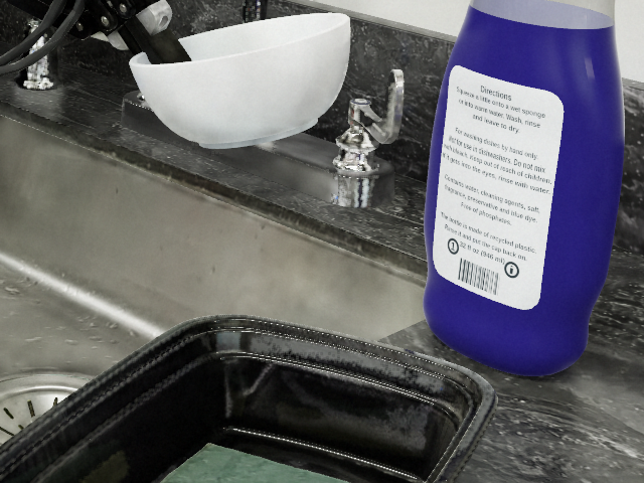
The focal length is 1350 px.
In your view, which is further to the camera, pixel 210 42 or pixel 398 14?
pixel 398 14

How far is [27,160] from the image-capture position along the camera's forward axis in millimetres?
1081

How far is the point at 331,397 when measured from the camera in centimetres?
60.1

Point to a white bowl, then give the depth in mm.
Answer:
(291,90), 679 mm

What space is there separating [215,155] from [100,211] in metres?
0.115

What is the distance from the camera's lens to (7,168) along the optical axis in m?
1.102

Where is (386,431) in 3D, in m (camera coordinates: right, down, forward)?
(0.028, 0.083, 0.591)

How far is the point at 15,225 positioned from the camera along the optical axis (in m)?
1.111

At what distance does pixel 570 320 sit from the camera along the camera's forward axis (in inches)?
26.22

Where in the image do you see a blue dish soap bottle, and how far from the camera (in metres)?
(514,72), 0.633 metres

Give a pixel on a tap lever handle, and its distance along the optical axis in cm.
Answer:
(393, 109), 80.7 cm

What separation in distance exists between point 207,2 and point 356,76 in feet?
0.520

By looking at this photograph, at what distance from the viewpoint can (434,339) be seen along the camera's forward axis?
721 mm

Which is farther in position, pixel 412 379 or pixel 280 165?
pixel 280 165

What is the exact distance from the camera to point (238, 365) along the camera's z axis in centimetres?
61.1

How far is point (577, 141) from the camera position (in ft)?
2.066

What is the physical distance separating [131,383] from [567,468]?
198mm

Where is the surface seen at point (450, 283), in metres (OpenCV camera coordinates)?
(0.066, 0.022, 0.697)

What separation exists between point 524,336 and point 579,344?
29 mm
